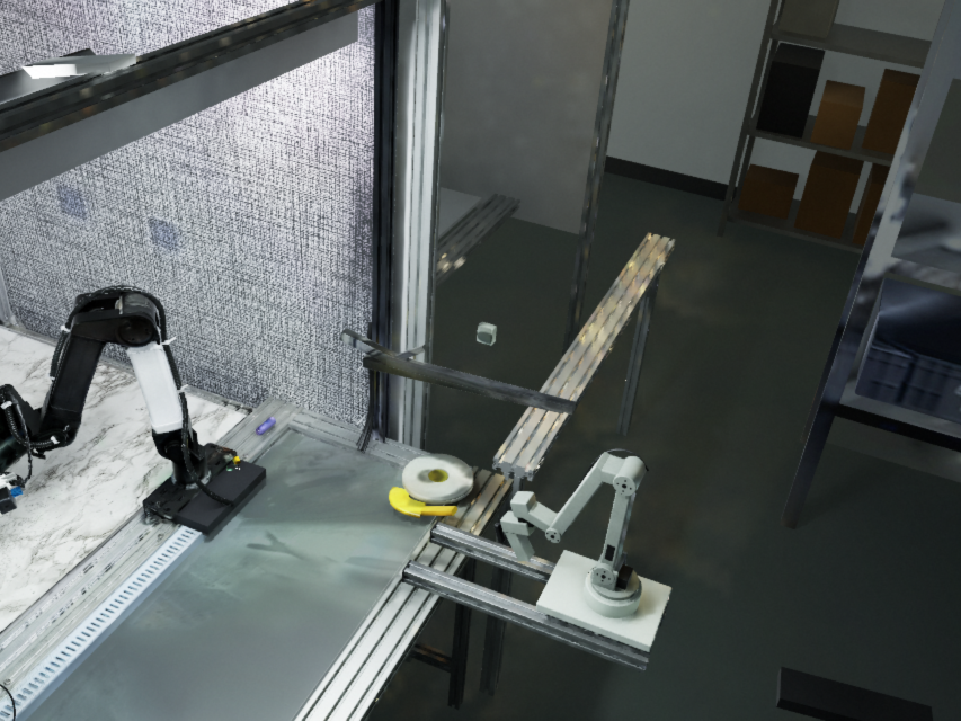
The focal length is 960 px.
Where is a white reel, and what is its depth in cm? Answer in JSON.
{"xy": [433, 474], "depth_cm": 189.5}
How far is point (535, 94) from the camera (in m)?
2.888
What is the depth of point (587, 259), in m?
3.060
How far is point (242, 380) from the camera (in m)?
2.108
